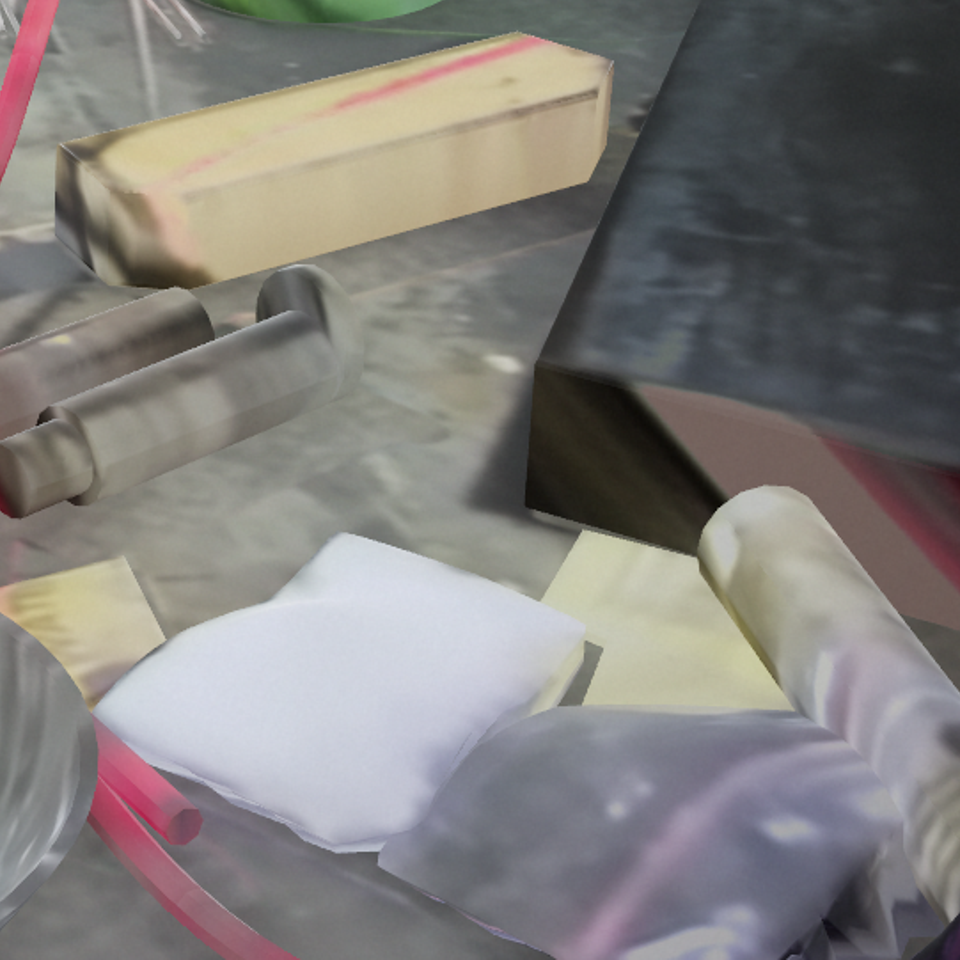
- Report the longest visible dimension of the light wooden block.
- Around 9.7 cm, longest side.
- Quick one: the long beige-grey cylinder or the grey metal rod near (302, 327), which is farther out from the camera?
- I think the grey metal rod.
